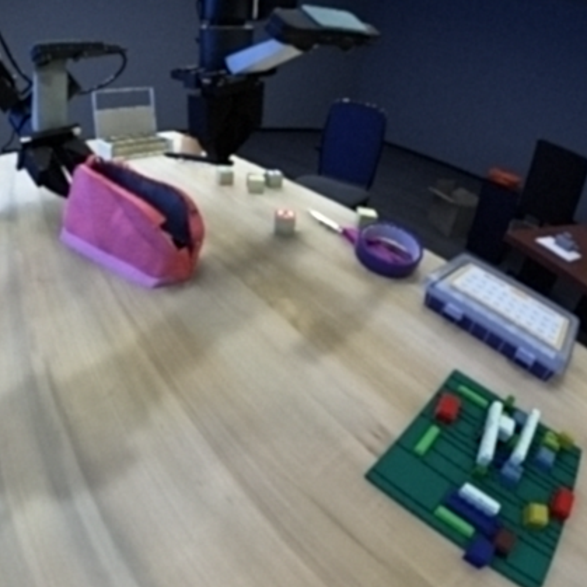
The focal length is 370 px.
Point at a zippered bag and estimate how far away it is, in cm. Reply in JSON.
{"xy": [115, 206], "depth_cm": 36.5}
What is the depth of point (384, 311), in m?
0.398
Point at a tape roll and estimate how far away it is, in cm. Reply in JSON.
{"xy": [364, 254], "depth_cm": 46.3}
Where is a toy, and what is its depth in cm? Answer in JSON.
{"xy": [512, 465], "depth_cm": 21.7}
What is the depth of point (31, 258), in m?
0.398
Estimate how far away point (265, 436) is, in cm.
24.6
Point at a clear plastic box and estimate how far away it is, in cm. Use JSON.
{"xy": [464, 301], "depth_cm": 36.5}
